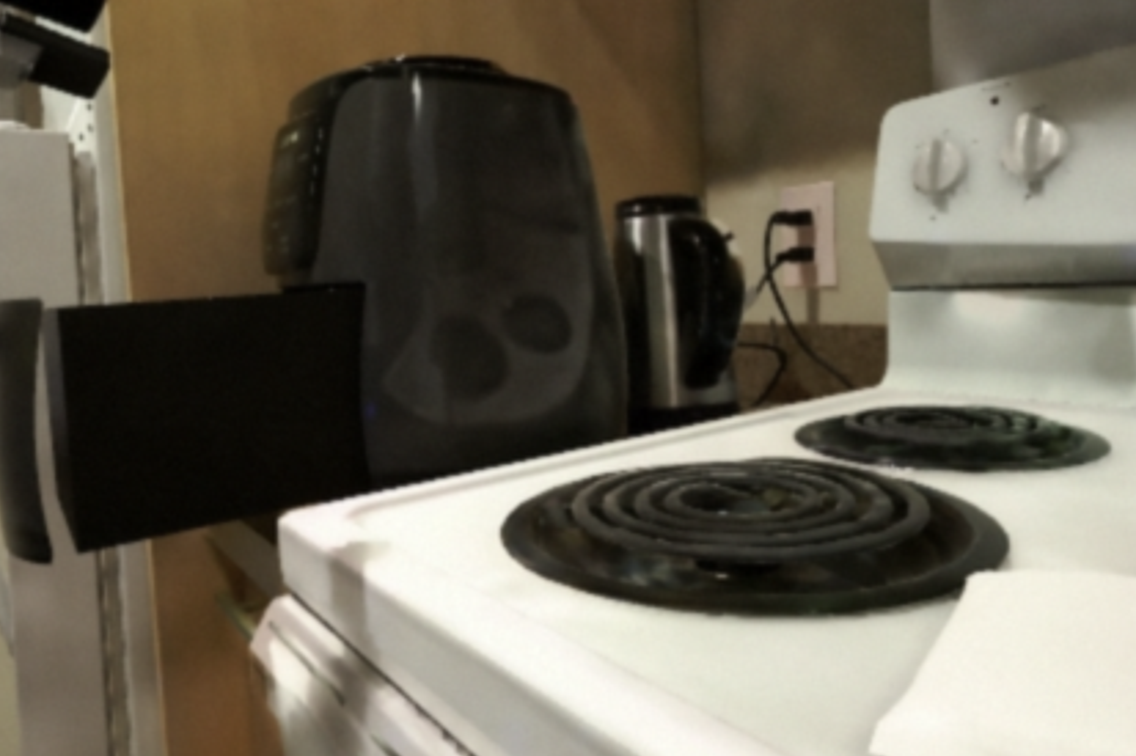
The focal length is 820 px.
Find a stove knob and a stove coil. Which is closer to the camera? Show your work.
Stove knob: pixel (1030, 160), depth ~ 62.5 cm
Stove coil: pixel (708, 537), depth ~ 34.7 cm
Comparison: 34.7 < 62.5
Answer: stove coil
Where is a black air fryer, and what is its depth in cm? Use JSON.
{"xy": [496, 240], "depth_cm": 57.6}
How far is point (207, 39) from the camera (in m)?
0.724
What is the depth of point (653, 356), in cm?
77.0
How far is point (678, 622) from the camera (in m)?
0.293
